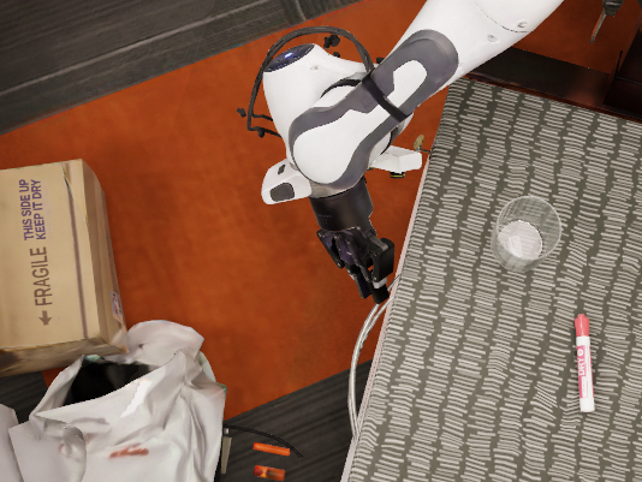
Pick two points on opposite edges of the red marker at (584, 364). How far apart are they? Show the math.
Physical size ≈ 9.4 cm
Edges: (583, 336), (587, 412)
Apparent size = √((587 − 583)² + (412 − 336)²) = 76 px
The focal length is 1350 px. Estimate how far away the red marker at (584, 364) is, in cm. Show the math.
Distance from the camera = focal length × physical size / apparent size = 1350 × 9.4 / 76 = 167.0 cm
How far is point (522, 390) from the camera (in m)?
1.685
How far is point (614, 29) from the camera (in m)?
2.457
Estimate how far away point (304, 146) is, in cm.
150.7
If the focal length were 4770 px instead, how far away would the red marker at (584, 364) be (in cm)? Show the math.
Distance from the camera = focal length × physical size / apparent size = 4770 × 9.4 / 76 = 590.0 cm
